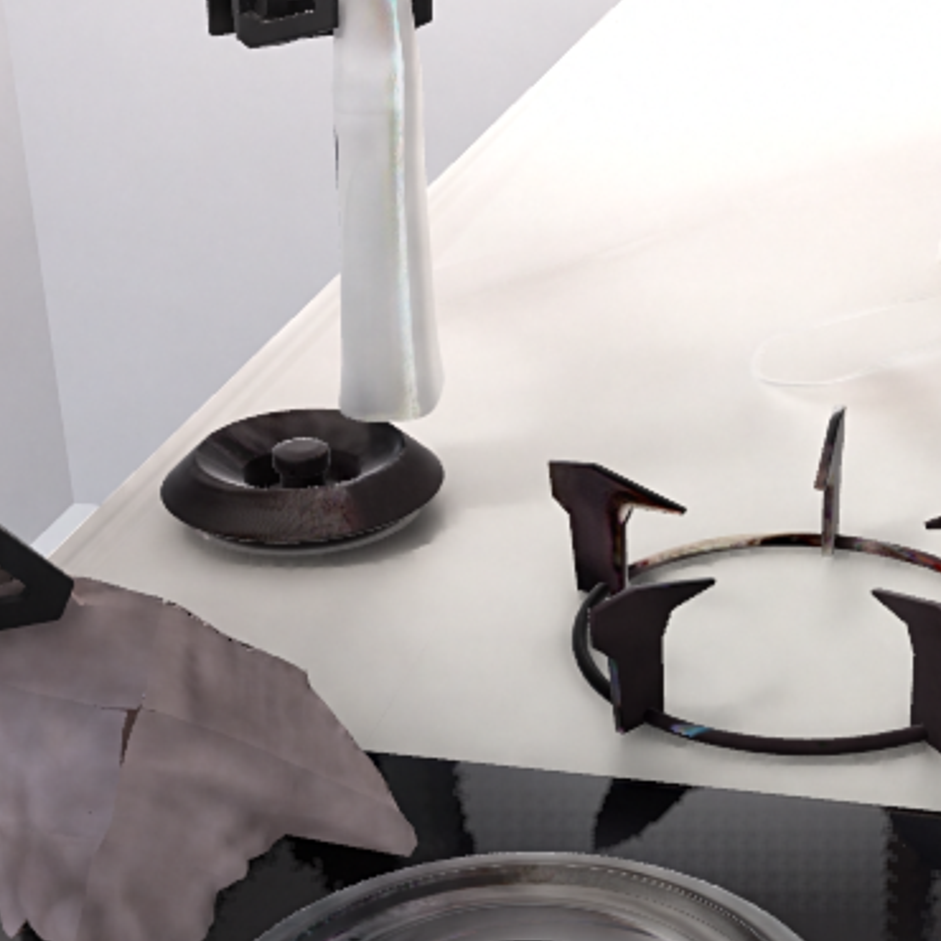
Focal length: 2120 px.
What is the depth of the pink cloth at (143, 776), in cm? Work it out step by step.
Real size: about 10.9 cm
Edge pixels: (58, 618), (213, 907)
Size in the image = sqrt((213 - 58)^2 + (907 - 618)^2) = 328 px
Depth = focal length * real size / size in the image = 2120 * 10.9 / 328 = 70.5 cm
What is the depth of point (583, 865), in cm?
75.4
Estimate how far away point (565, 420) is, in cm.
115.6
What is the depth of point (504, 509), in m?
1.054
